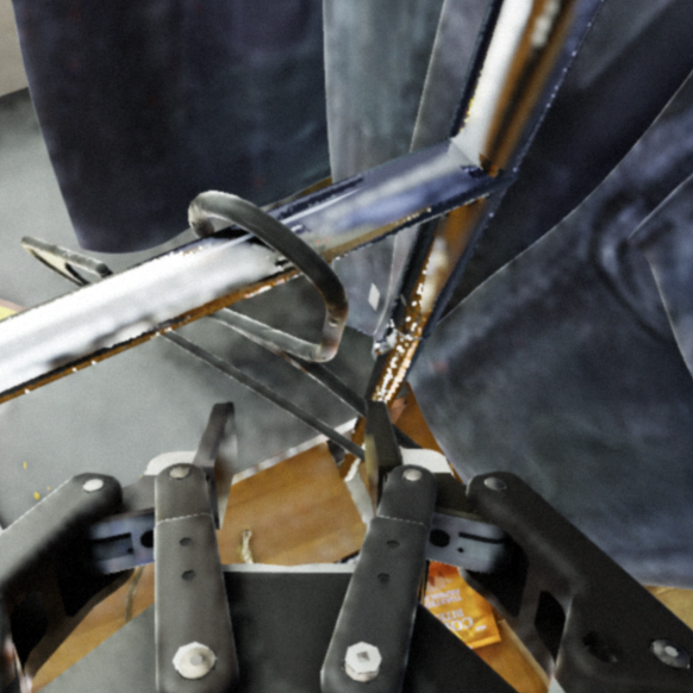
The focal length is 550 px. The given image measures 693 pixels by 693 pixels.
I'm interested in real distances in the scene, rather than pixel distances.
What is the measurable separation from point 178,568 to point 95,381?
0.53m

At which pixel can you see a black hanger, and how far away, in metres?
[204,213], 0.155 metres

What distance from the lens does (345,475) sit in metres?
0.83

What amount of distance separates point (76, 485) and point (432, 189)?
12.2cm

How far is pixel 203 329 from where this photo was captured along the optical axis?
59.2 centimetres

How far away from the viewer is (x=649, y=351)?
0.623 ft

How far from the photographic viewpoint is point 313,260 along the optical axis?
14.8cm

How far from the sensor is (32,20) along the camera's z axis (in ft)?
1.02

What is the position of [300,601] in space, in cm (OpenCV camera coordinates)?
(-0.8, 4.6, 9.7)

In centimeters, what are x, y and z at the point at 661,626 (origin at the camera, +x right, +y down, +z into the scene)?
(5.2, 4.6, 9.1)

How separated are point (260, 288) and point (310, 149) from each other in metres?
0.34

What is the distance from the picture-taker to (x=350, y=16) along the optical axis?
25.0 centimetres

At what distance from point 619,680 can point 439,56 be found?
0.640 feet

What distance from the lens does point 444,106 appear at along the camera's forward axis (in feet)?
0.71

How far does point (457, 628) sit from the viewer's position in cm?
88.6

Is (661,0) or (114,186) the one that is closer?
(661,0)

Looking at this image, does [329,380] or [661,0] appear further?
[329,380]

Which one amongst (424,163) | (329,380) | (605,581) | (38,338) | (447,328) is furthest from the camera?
(447,328)
